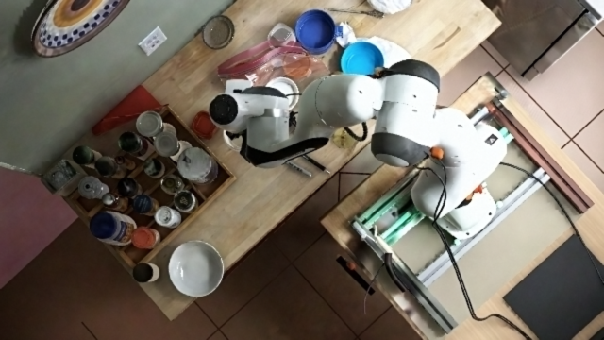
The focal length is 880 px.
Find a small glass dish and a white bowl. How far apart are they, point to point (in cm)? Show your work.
Small glass dish: pixel (217, 33), depth ≈ 240.2 cm
White bowl: pixel (199, 264), depth ≈ 233.8 cm
Difference in the image plane ≈ 62.5 cm
Depth difference = 240.2 - 233.8 = 6.4 cm
Straight-line distance = √(difference in the image plane² + depth difference²) = √(62.5² + 6.4²) = 62.8 cm
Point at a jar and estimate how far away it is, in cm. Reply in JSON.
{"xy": [142, 274], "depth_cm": 224.2}
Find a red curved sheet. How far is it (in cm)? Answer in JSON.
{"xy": [117, 119], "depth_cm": 226.5}
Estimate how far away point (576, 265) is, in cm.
235.1
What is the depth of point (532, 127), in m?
2.401
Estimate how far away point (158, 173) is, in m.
2.305
